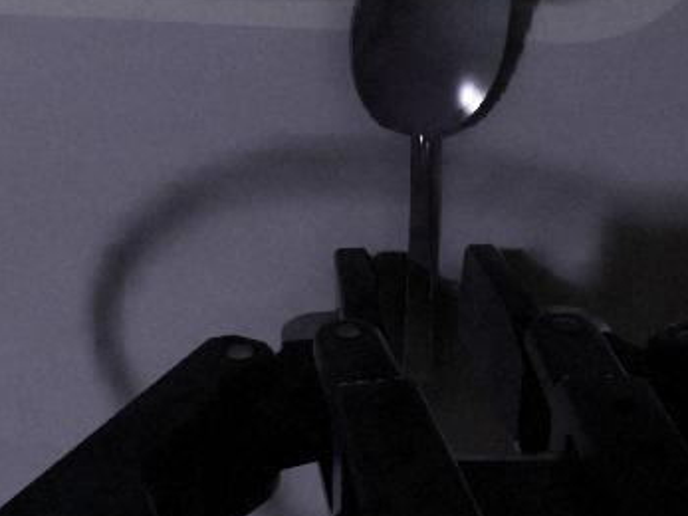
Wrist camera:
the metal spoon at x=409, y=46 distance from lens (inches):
6.8
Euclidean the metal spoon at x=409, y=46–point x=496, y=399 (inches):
3.2
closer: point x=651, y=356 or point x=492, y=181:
point x=651, y=356
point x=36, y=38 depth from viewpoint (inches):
6.6
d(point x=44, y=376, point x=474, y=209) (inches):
4.7
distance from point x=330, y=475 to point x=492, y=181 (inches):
3.5
